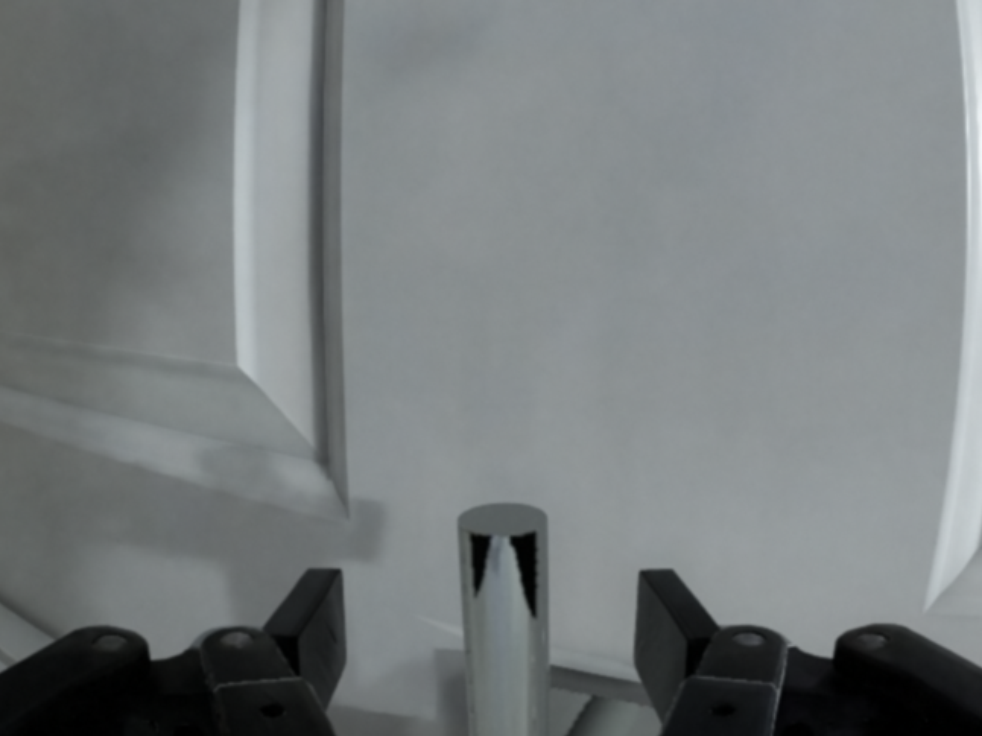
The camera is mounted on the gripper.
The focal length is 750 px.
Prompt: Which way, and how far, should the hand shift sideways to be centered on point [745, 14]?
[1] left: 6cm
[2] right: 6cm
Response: [2] right: 6cm

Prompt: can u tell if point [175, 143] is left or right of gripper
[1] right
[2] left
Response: [2] left

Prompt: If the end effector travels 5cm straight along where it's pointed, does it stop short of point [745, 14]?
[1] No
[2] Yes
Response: [1] No

